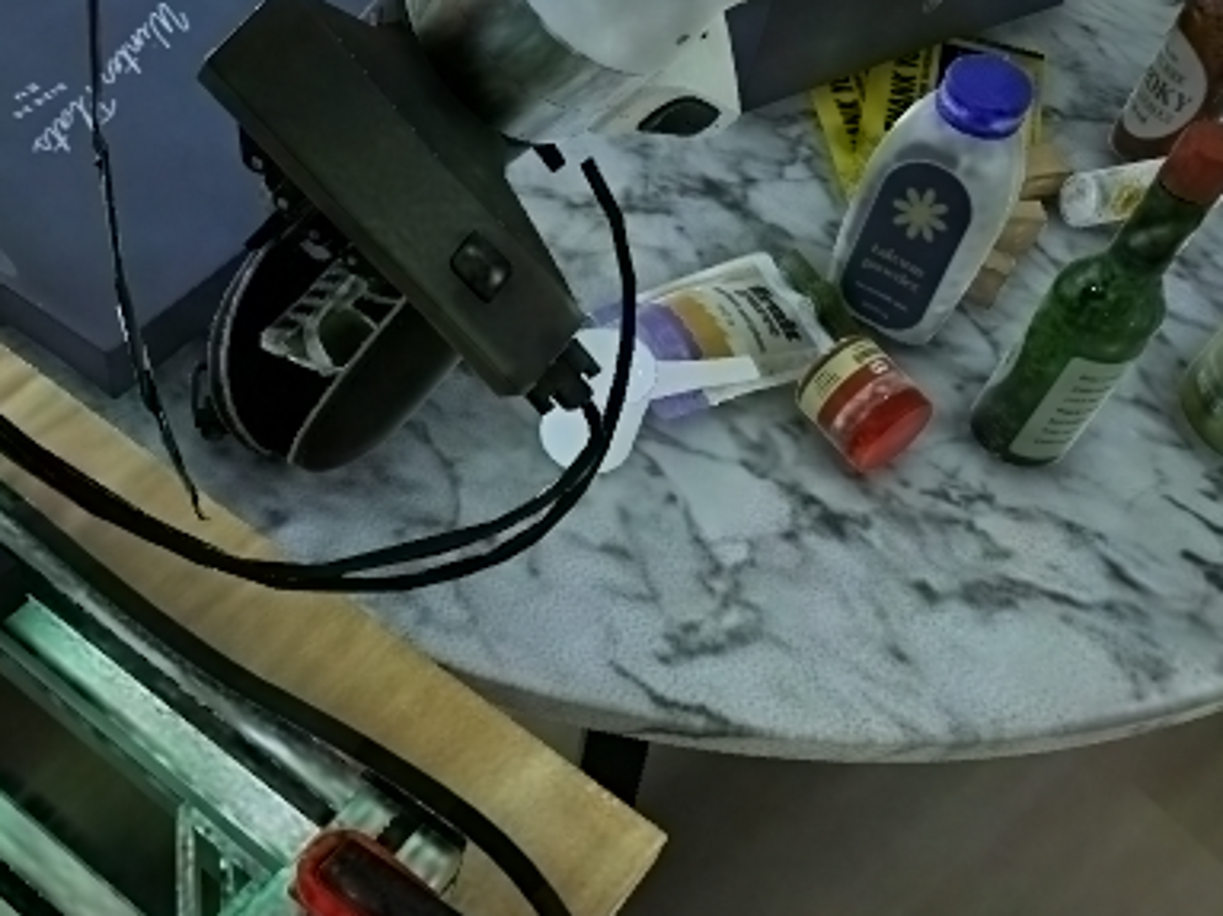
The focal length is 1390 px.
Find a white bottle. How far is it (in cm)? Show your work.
Location: (937, 173)
Endpoints: (859, 184), (989, 249)
Apparent span = sqrt((989 - 859)**2 + (249 - 184)**2) = 145 px
Real span ~ 6.7 cm
Depth = focal length * real span / apparent span = 1390 * 6.7 / 145 = 64.2 cm
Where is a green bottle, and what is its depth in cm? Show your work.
Location: (1103, 343)
Endpoints: (1050, 285), (1141, 353)
Apparent span = sqrt((1141 - 1050)**2 + (353 - 285)**2) = 114 px
Real span ~ 4.8 cm
Depth = focal length * real span / apparent span = 1390 * 4.8 / 114 = 58.5 cm
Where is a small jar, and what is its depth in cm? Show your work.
Location: (860, 384)
Endpoints: (813, 421), (884, 353)
Apparent span = sqrt((884 - 813)**2 + (421 - 353)**2) = 98 px
Real span ~ 4.3 cm
Depth = focal length * real span / apparent span = 1390 * 4.3 / 98 = 61.0 cm
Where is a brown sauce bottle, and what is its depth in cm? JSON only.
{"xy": [1211, 55], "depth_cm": 73.5}
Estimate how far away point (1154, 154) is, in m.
0.787
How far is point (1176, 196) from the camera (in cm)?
54.4
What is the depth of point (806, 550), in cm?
62.7
